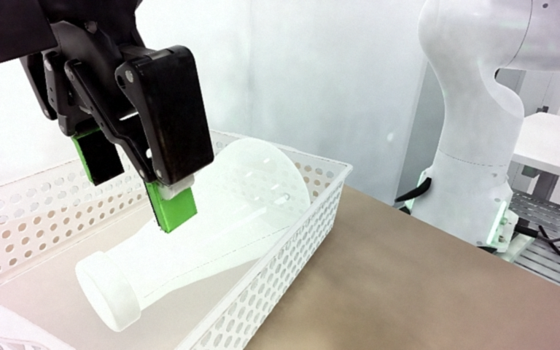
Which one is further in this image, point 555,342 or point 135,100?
point 555,342

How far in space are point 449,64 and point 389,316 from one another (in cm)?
40.1

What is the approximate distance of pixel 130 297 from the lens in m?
0.243

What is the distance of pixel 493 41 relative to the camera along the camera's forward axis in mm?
527

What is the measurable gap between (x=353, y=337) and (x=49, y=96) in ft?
0.823

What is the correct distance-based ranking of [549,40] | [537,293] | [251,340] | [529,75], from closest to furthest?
[251,340]
[537,293]
[549,40]
[529,75]

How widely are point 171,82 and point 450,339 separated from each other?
26.5 cm

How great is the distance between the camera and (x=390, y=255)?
1.250 ft

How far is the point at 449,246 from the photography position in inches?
16.01

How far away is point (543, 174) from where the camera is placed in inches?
42.17

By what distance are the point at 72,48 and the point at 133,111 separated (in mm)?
40

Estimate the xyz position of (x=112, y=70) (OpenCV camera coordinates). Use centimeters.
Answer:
(-7.4, -4.6, 17.2)

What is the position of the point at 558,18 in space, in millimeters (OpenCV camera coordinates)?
(356, -200, 500)

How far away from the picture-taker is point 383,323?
0.974 feet

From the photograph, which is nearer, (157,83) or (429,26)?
(157,83)

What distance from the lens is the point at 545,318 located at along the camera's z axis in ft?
1.046

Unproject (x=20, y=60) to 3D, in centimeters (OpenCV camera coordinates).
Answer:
(-15.7, -7.0, 23.7)

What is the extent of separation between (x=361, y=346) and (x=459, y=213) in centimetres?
42.6

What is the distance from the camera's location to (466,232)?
0.631 metres

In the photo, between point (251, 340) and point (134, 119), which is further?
point (251, 340)

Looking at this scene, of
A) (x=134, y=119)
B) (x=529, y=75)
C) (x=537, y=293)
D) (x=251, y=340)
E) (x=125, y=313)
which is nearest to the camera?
(x=134, y=119)

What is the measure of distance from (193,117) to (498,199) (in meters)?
0.584

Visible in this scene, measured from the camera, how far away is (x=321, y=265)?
1.168 feet
